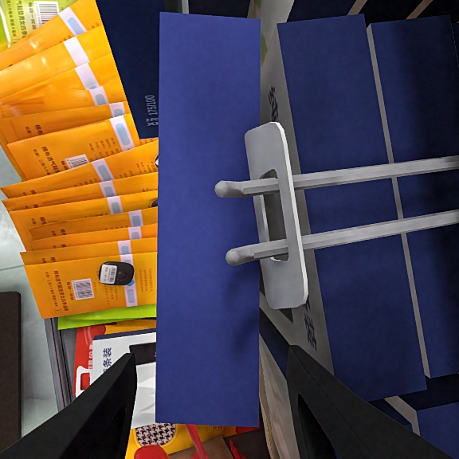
[request] Which side of the fingers is the dark blue box located at x=190, y=73 on, and how far over? Reply in plain English.
[reply] The sideways correction needed to align the end effector with the dark blue box located at x=190, y=73 is 0.005 meters to the left.
[request] How much left-right adjustment before the fingers are lined up with the green packet located at x=135, y=309? Reply in plain English.
[reply] I need to move sideways to line up with the green packet located at x=135, y=309, and the move is 0.125 meters to the left.
[request] Tell me whether the orange packet located at x=139, y=230 is left or right of the end effector. Reply in plain English.
[reply] Aligning the TCP with the orange packet located at x=139, y=230 requires a shift to the left.
[request] How far does the hand have to reach forward to get level with the orange packet located at x=139, y=230? Reply in plain English.
[reply] The along-axis distance from the fingertips to the orange packet located at x=139, y=230 works out to 0.343 meters.
[request] Along the approach vector, what's the offset from the TCP to the green packet located at x=135, y=309? Reply in plain English.
[reply] The gripper's remaining advance to be level with the green packet located at x=135, y=309 is 0.359 meters.
[request] gripper axis vs the spot at x=152, y=156: inside 0.04 meters? (yes/no)
[reply] no
[request] How much reach is still needed along the approach axis to get level with the dark blue box located at x=190, y=73? Reply in plain English.
[reply] The fingertips would come level with the dark blue box located at x=190, y=73 after a forward move of 0.027 meters.
